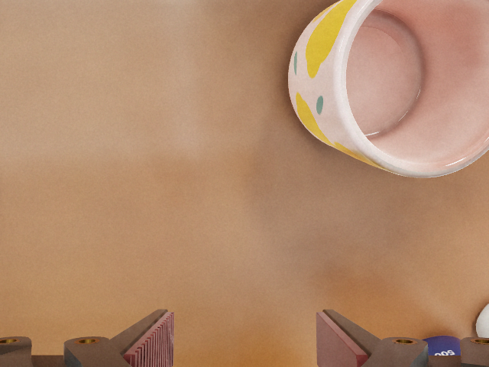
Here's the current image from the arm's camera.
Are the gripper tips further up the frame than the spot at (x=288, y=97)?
Nope.
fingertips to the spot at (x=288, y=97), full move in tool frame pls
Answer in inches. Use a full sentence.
The fingertips will meet the spot at (x=288, y=97) after a gripper-frame move of 1.2 in to the right, 5.3 in up and 3.9 in forward.
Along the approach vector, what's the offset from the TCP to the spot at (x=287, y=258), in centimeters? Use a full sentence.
Projected onto the approach axis, the distance from the fingertips to the spot at (x=287, y=258) comes to 13.8 cm.
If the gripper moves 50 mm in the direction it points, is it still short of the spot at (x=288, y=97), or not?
Yep.
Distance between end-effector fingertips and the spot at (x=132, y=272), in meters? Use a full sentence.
The Euclidean distance from the gripper fingertips to the spot at (x=132, y=272) is 0.152 m.
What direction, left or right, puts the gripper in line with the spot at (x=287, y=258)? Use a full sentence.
The side of the gripper that the spot at (x=287, y=258) is on is the right.
